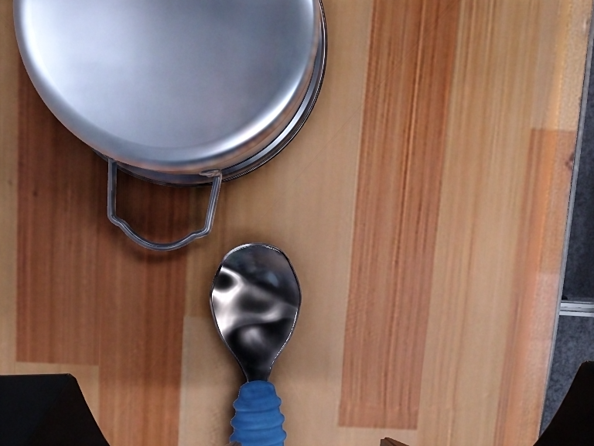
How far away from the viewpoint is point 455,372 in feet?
0.606

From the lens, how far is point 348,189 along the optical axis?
176 mm

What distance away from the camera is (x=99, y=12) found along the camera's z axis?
0.136 meters

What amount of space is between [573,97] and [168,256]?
158 mm

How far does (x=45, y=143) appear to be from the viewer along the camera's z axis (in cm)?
17.0

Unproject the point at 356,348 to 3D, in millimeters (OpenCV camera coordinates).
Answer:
(22, 47, 182)

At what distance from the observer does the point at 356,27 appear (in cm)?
17.0

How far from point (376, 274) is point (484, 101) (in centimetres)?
7.4

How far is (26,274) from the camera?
17.4cm

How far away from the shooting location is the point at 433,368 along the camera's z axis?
0.184 metres

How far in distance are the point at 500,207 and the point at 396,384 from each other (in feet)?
0.253

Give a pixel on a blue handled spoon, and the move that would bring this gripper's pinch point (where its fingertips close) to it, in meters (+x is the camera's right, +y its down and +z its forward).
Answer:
(242, 315), offset (-0.024, -0.037, 0.028)

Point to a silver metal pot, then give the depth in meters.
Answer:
(234, 107), 0.140 meters

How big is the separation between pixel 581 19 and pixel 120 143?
0.538ft

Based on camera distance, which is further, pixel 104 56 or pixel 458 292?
pixel 458 292

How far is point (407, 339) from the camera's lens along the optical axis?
183mm

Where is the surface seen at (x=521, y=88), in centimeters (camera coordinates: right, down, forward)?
(8.1, -4.9, 17.4)

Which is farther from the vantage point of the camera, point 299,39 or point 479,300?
point 479,300
